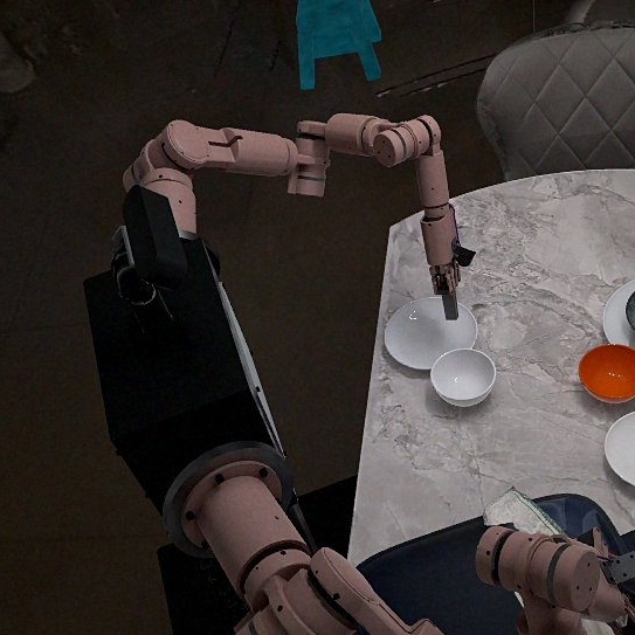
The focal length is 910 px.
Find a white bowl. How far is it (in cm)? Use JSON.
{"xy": [462, 373], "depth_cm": 166.0}
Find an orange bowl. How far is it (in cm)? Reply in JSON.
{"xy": [626, 368], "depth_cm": 158.3}
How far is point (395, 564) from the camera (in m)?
1.275
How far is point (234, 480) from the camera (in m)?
1.071
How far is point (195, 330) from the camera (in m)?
1.171
